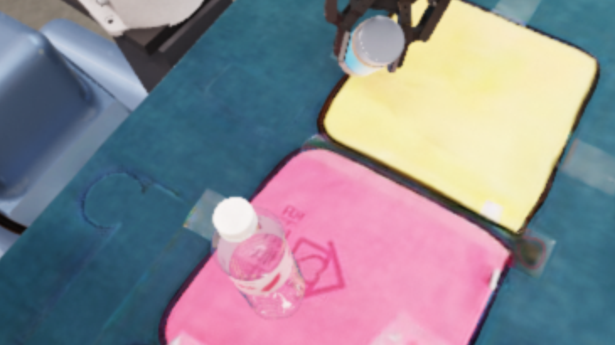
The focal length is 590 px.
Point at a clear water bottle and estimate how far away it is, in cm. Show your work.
Position in the image: (258, 270)
Edges: (234, 284), (289, 249)
Apparent size = sqrt((289 - 234)^2 + (284 - 249)^2) = 65 px
Physical size: about 5.5 cm
Depth = focal length * physical size / apparent size = 590 * 5.5 / 65 = 49.9 cm
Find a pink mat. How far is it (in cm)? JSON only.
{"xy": [383, 251], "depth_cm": 65.5}
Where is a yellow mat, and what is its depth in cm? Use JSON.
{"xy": [438, 133], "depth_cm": 73.0}
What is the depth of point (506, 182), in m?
0.692
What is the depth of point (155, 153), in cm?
73.4
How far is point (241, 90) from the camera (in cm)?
77.9
